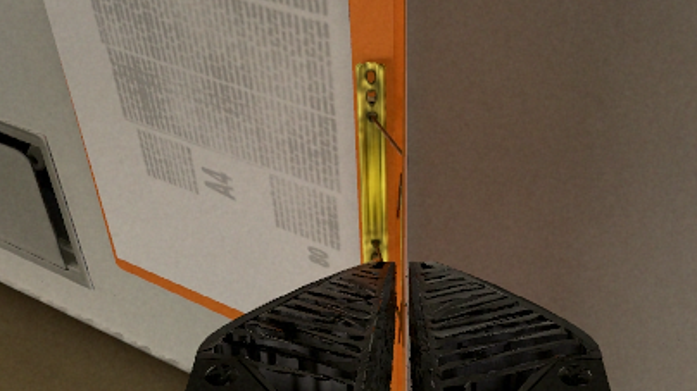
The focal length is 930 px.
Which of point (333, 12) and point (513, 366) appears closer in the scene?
point (513, 366)

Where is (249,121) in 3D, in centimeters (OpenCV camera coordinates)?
(-5.3, -3.9, 50.3)

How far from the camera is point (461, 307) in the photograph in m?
0.15

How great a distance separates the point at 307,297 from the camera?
15.7 centimetres

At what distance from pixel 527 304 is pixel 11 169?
595 mm

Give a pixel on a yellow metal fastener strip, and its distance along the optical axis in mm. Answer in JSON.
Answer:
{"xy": [380, 186], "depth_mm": 467}

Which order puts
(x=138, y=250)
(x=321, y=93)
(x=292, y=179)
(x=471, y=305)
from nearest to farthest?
(x=471, y=305) → (x=321, y=93) → (x=292, y=179) → (x=138, y=250)

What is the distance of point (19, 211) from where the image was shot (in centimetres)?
71.0

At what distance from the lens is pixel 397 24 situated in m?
0.41

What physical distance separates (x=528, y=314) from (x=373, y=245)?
343 mm

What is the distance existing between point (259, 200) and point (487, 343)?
0.41 metres

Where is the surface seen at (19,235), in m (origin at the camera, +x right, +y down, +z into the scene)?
(-0.251, 0.031, 0.732)

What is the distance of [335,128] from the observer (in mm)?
469

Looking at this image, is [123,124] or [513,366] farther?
[123,124]

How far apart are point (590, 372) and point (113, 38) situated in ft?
1.47

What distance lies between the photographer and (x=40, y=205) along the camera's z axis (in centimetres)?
68.8

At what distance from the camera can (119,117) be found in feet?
1.86

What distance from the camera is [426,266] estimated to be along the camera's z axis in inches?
6.90
